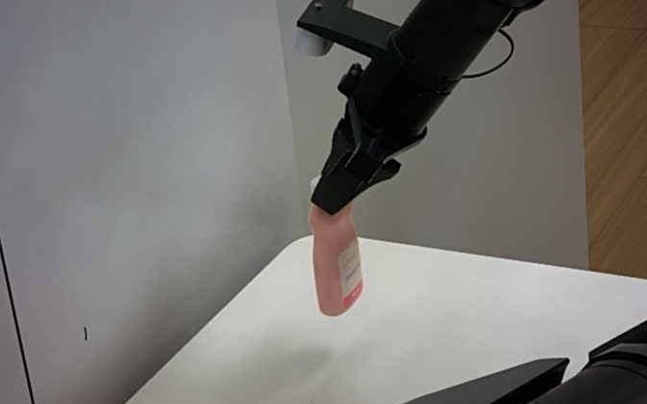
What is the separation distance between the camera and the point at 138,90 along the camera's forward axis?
123.0cm

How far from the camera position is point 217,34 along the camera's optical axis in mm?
1324

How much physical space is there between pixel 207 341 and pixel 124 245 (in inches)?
5.10

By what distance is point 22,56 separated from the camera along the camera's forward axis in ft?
3.60

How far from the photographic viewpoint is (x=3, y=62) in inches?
42.55

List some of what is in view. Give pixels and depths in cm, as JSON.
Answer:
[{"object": "pink bottle", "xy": [344, 260], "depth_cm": 122.1}]

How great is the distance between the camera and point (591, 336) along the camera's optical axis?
1.26 metres

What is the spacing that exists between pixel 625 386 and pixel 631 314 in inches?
36.91

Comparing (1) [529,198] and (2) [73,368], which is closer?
(2) [73,368]

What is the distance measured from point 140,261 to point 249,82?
0.21 metres

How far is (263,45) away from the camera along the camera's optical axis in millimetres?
1395

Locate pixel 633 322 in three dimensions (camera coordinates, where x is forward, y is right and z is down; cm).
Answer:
(127.6, 24.9, 9.7)

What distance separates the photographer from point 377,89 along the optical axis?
113.3cm

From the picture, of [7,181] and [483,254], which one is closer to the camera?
[7,181]

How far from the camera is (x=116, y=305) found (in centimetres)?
124.0

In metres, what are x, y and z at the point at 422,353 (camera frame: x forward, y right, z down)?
(1.269, 0.079, 0.121)

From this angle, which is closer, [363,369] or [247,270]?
[363,369]

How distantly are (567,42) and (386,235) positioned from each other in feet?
1.84
